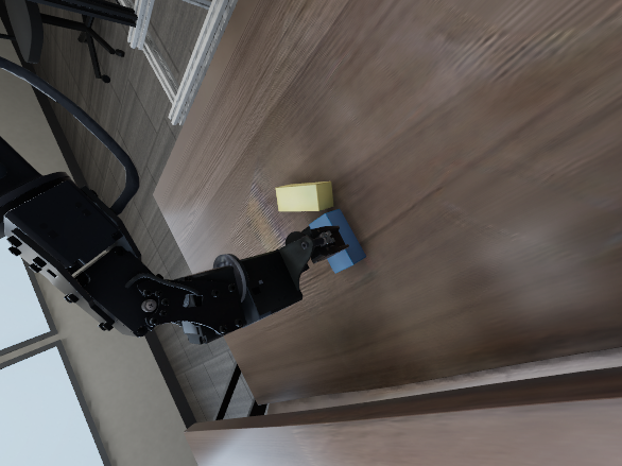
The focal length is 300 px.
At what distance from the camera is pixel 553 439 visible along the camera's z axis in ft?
0.431

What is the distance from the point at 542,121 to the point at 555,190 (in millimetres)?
48

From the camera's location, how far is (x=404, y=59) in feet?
0.821

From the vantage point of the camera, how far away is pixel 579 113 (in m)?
0.194

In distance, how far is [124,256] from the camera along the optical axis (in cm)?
15.9

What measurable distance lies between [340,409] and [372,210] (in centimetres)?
18.0

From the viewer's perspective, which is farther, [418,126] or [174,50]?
[174,50]

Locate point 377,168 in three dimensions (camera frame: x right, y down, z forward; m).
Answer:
(0.064, -0.063, 0.289)

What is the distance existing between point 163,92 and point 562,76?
2.092m

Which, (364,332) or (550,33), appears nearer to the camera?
(550,33)

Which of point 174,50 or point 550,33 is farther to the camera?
point 174,50

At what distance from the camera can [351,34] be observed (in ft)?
0.895

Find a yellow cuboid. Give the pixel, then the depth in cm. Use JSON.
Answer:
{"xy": [308, 195], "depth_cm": 31.4}

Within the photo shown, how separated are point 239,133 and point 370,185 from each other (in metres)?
0.208

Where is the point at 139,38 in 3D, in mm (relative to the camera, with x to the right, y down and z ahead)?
(-317, -359, 538)

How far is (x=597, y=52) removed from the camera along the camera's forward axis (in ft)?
0.602

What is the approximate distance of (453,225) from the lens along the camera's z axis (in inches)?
10.15

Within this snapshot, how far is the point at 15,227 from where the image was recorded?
12.1cm
